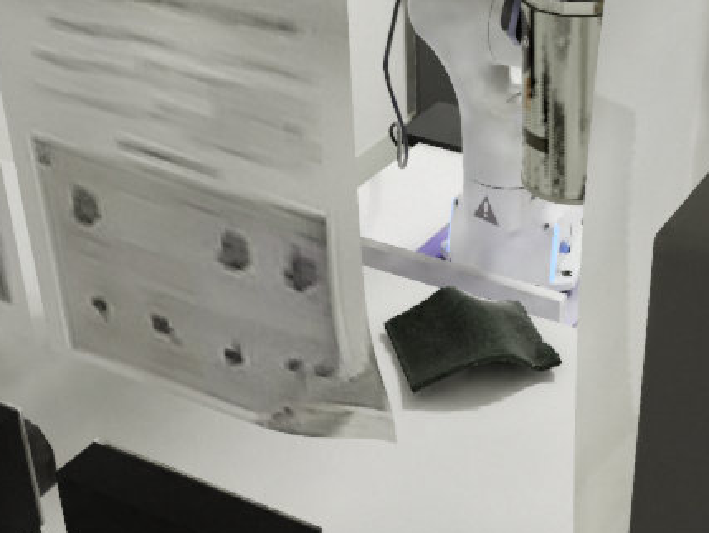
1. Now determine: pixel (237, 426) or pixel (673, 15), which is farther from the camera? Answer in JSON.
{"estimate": "pixel (237, 426)"}
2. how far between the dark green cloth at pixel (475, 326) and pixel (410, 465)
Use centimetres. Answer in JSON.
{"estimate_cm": 16.6}
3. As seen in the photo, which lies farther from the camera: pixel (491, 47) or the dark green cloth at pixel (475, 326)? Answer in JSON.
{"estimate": "pixel (491, 47)"}
